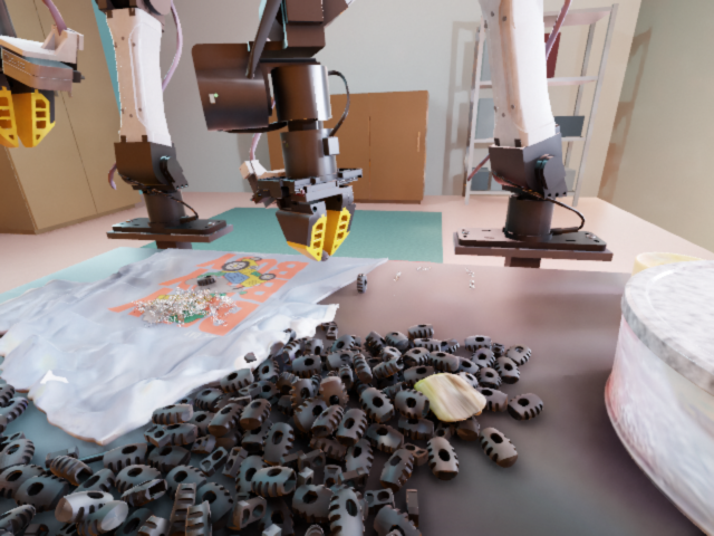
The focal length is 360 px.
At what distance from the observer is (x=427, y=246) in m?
1.95

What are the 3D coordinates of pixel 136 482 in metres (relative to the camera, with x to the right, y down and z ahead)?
(-0.112, 0.109, 0.182)

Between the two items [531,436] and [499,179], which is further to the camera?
[499,179]

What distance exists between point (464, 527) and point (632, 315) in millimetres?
136

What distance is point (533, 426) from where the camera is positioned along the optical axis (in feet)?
0.73

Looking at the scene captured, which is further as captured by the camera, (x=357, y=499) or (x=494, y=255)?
(x=494, y=255)

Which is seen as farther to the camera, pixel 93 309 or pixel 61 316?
pixel 93 309

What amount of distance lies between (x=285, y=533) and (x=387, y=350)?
132mm

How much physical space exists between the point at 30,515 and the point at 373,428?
16.9 centimetres

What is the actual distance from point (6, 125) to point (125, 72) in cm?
22.5

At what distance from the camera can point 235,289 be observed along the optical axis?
416mm

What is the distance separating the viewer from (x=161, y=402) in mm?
233

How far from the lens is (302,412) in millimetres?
208

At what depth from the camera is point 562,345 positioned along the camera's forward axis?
0.986 ft

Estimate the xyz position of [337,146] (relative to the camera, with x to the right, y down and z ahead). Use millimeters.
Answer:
(-20, -126, 372)

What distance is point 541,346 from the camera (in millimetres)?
300

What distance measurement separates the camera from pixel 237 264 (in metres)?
0.49
